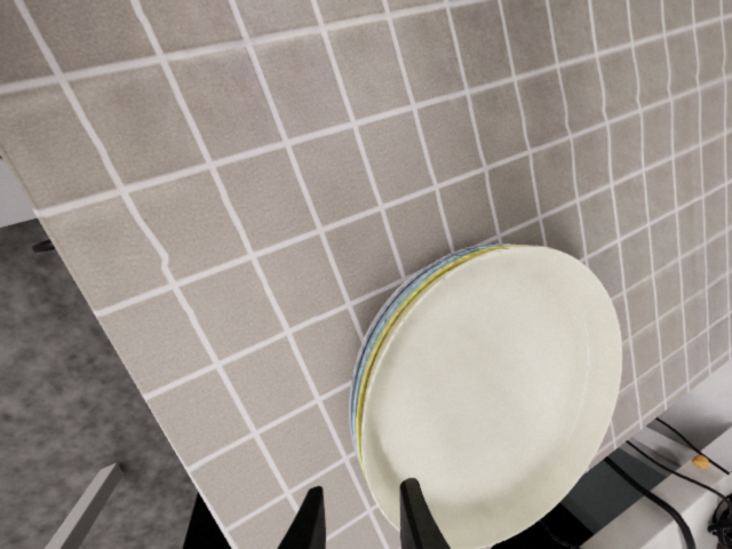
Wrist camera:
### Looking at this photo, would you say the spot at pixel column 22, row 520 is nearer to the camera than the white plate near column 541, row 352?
No

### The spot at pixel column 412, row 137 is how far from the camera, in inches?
6.8

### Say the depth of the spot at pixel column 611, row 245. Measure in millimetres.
241

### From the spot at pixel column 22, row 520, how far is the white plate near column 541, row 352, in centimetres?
129.5

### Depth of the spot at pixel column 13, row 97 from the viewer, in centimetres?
11.6

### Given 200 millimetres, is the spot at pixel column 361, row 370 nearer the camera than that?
Yes

